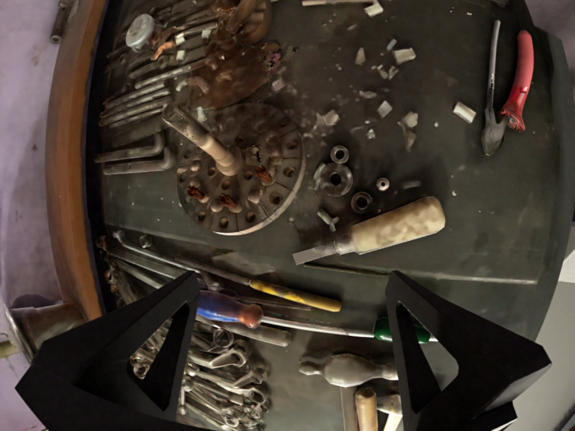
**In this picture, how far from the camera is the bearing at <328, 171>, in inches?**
~9.2 inches.

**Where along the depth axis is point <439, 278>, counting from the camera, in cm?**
~22.1 centimetres.

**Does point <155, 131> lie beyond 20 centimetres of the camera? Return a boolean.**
True

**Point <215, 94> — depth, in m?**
~0.267 metres.

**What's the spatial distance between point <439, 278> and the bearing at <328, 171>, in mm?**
~151 millimetres.

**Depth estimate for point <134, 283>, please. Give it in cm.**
~37.8 centimetres.

